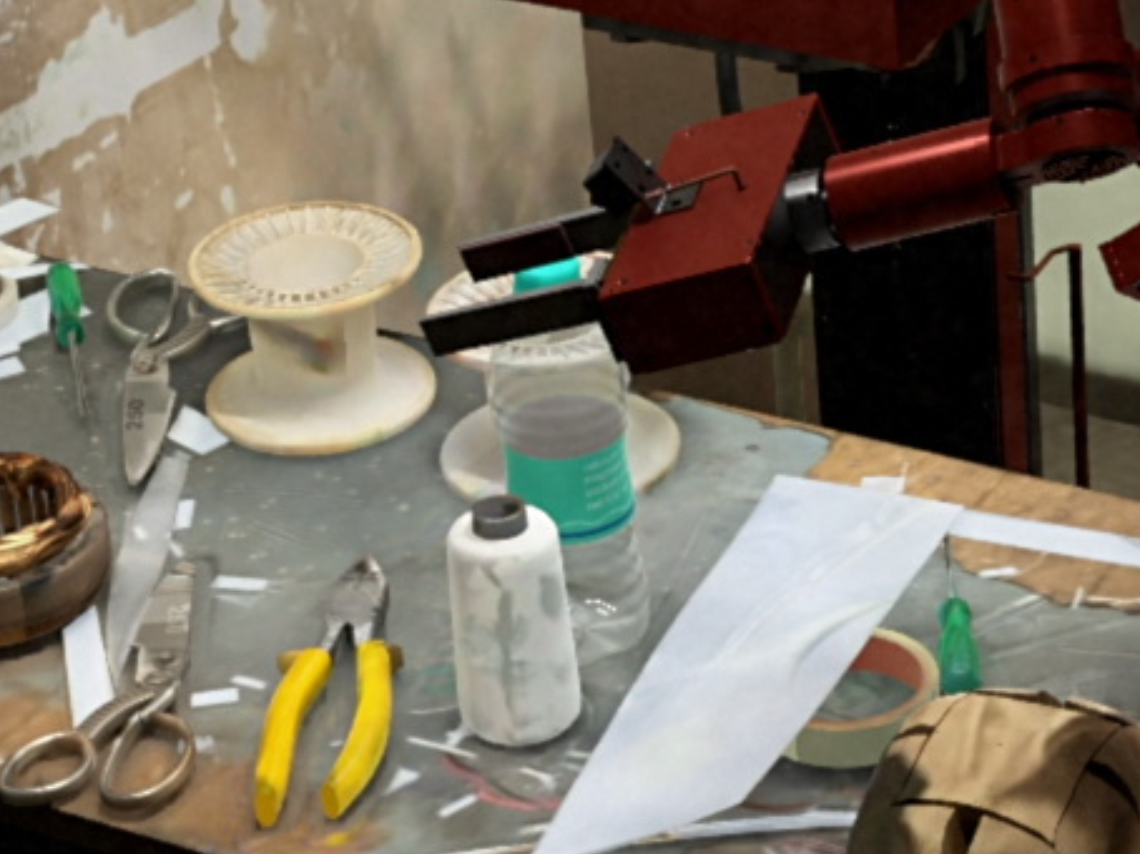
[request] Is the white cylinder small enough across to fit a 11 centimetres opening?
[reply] yes
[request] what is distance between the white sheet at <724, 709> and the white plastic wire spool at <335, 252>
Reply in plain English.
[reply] Measured point to point, the white sheet at <724, 709> and the white plastic wire spool at <335, 252> are 47 centimetres apart.
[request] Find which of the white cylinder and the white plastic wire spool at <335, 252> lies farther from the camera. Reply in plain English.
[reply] Of the white cylinder and the white plastic wire spool at <335, 252>, the camera is farther from the white plastic wire spool.
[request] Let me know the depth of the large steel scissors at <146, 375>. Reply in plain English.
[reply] Seen from the camera, the large steel scissors at <146, 375> lies at a depth of 249 centimetres.
